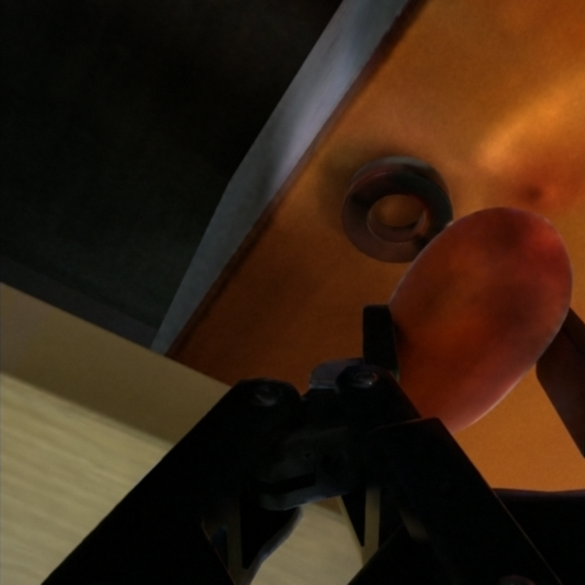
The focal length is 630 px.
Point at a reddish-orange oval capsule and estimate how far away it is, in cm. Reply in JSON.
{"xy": [504, 271], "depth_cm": 13.2}
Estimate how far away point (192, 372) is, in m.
0.198
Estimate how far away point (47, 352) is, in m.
0.176
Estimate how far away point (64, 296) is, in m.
1.151
